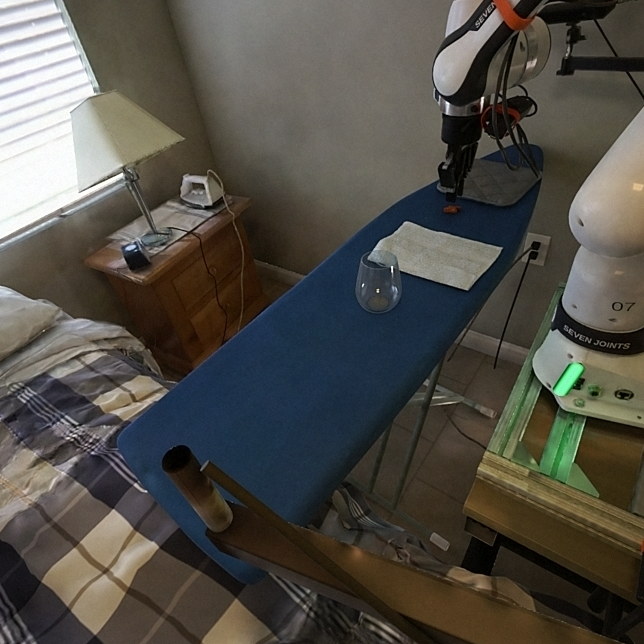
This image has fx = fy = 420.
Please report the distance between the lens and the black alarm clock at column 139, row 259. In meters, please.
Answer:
1.53
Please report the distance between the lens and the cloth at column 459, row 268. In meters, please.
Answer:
0.92
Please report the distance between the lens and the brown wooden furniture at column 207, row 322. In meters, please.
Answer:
1.90
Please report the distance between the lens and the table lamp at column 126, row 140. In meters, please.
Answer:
1.33
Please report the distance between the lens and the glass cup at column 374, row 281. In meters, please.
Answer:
0.79
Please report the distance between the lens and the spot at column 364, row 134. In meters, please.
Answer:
1.60
